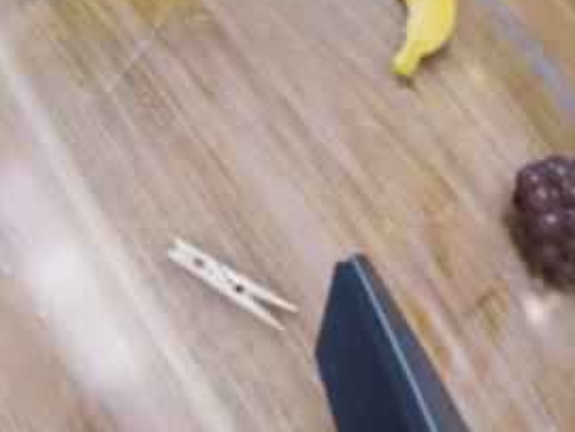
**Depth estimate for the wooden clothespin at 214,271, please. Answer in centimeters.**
The depth is 25 cm.

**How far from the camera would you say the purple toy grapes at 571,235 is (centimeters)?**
It's 26 cm away.

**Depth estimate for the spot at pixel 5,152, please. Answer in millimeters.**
The spot at pixel 5,152 sits about 251 mm away.

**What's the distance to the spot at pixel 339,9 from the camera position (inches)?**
Close to 13 in.

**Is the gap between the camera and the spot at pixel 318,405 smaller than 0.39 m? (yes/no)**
Yes

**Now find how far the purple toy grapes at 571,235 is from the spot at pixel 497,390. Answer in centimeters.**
About 10 cm apart.

